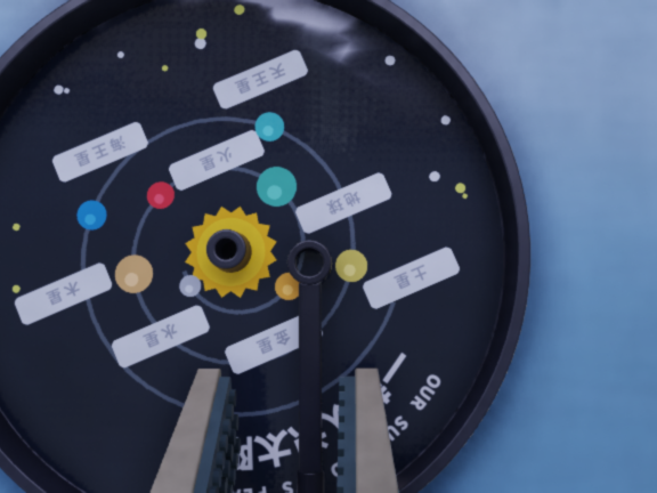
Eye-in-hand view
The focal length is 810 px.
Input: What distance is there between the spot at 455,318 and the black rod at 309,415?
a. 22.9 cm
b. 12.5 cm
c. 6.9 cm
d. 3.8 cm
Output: d
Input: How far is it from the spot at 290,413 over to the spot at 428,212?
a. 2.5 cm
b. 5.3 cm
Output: b
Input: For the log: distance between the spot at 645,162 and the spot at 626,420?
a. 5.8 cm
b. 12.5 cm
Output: a
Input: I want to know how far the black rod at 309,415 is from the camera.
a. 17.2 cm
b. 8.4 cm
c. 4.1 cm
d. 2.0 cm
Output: a
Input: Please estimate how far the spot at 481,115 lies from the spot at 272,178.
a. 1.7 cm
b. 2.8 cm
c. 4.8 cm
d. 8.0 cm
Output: c
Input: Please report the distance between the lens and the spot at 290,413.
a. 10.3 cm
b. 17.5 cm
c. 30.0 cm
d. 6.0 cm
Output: b
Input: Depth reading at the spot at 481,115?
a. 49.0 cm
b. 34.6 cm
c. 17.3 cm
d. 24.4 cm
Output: c
